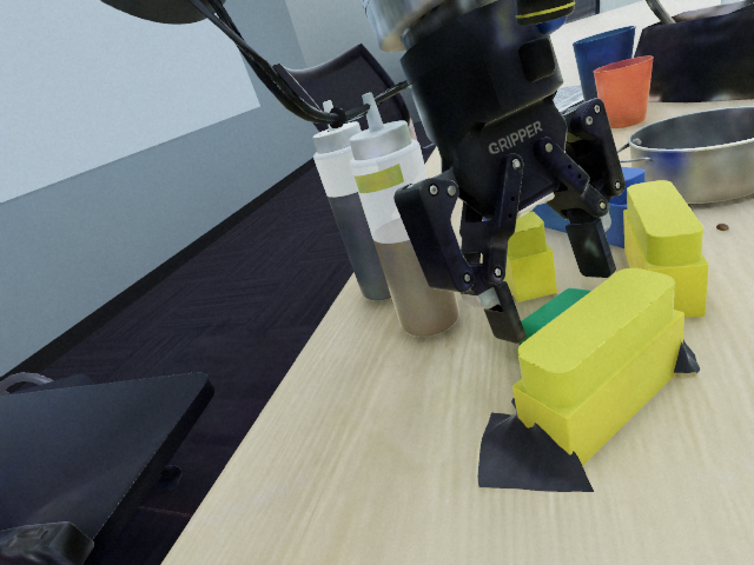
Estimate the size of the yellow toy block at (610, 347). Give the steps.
True span ≈ 9.9 cm
Edge pixels: (527, 428), (673, 286)
Span in pixels = √((673 - 527)² + (428 - 286)²) = 204 px
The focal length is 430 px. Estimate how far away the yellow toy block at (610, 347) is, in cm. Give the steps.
Distance = focal length · true span / span in pixels = 430 · 9.9 / 204 = 20.9 cm
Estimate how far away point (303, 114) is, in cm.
21.7
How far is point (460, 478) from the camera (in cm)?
21.9
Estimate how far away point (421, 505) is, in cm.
21.3
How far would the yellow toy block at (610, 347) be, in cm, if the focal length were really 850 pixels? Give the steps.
Distance = focal length · true span / span in pixels = 850 · 9.9 / 204 = 41.2 cm
